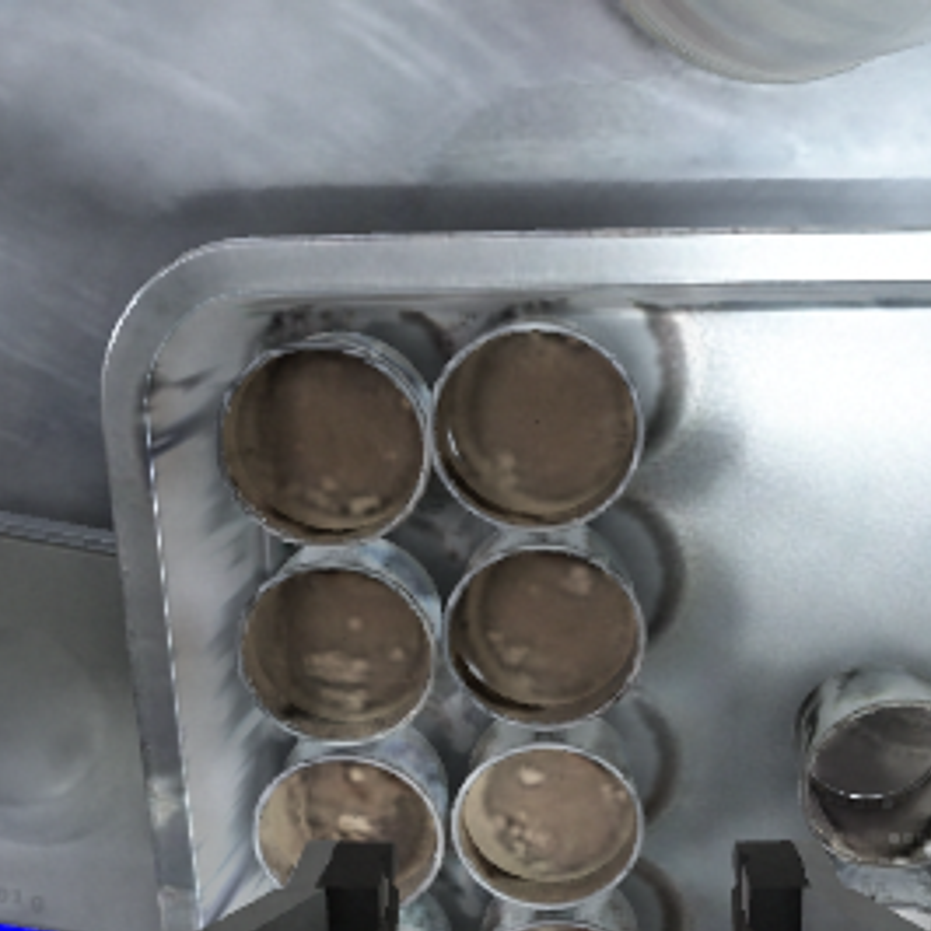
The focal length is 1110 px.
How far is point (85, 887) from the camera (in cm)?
26.3
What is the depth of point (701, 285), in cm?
19.4
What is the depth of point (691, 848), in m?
0.274
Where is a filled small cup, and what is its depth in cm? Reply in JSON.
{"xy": [351, 470], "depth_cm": 22.8}
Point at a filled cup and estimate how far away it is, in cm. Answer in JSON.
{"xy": [554, 789], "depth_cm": 25.2}
